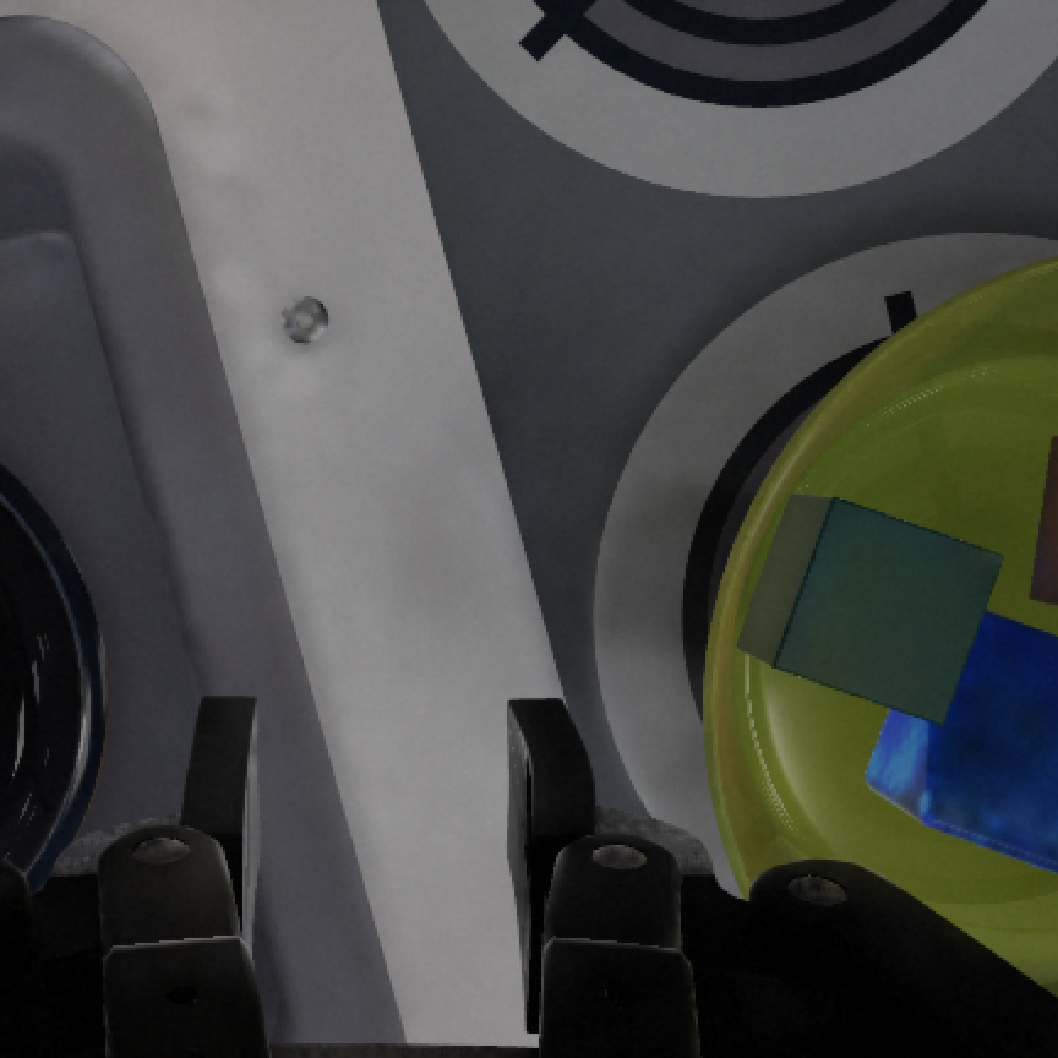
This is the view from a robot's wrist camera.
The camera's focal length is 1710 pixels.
The green block at (855, 601) less wide than 1.8 centimeters? -> no
For the log: distance between the green block at (855, 601) and the blue block at (1024, 728) in cm? -> 3.4
